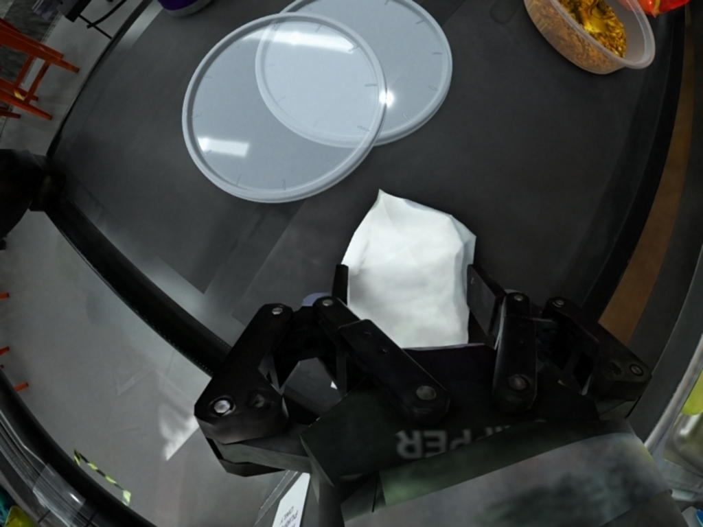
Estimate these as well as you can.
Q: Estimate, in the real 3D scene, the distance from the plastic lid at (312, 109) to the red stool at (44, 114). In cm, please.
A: ~180.8cm
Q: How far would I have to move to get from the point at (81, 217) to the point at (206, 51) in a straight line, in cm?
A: ~15.0cm
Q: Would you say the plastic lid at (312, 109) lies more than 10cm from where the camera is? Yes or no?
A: yes
